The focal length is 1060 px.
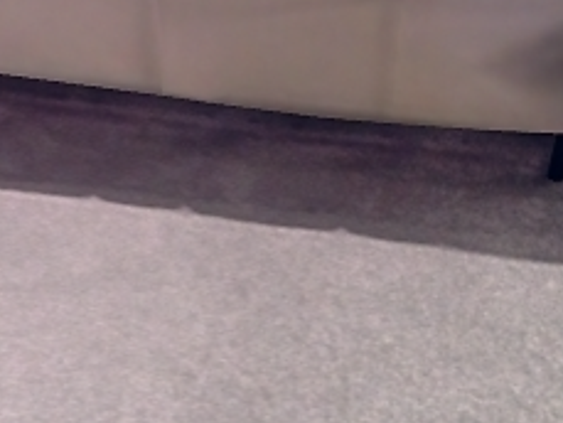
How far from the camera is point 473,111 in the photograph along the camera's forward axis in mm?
1204

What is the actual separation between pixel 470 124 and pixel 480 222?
11.1 cm

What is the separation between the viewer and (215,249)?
116.5 cm

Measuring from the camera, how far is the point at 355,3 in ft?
3.803

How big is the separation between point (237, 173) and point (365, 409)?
402 millimetres

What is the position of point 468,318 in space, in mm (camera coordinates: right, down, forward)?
(189, 109, 1082)

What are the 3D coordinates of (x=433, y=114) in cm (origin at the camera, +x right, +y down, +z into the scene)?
(17.0, -10.8, 121.6)

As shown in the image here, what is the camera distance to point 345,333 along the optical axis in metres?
1.061

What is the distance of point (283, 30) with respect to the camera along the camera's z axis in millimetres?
1192

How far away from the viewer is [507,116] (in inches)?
47.22

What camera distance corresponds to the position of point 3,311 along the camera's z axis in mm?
1079

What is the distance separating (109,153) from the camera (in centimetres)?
131.3

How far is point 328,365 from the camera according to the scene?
40.33 inches

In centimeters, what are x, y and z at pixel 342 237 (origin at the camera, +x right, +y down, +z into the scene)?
(6.8, 2.9, 118.5)
